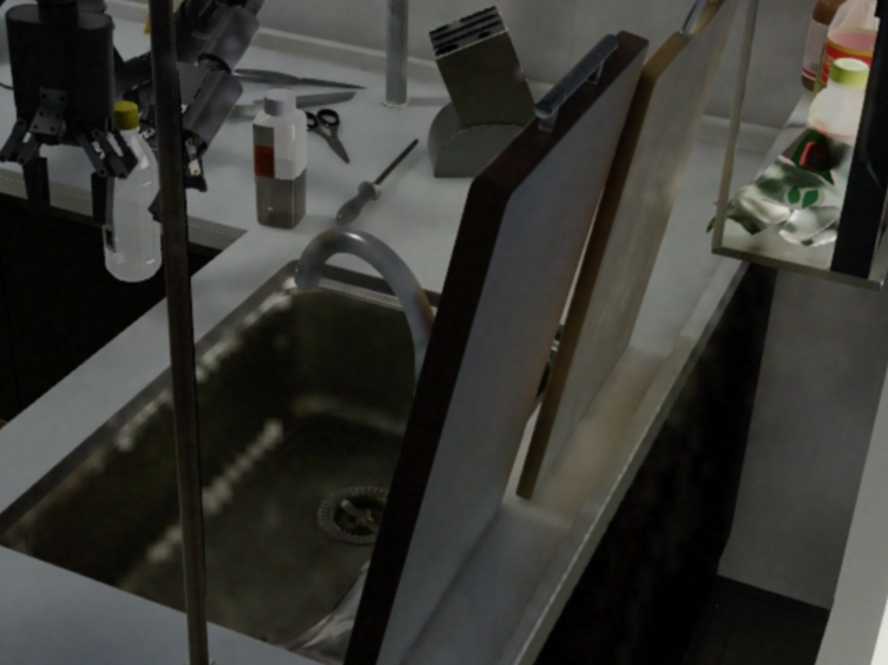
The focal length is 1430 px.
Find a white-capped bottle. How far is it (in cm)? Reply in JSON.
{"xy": [274, 192], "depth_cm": 183.4}
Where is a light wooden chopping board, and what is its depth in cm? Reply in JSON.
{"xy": [636, 194], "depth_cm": 126.8}
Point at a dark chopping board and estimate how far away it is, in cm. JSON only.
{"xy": [488, 353], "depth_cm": 100.2}
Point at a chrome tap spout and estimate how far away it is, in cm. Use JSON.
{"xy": [400, 284], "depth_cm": 122.0}
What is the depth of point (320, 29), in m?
2.389
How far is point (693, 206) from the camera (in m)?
1.963
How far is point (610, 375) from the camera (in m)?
1.588
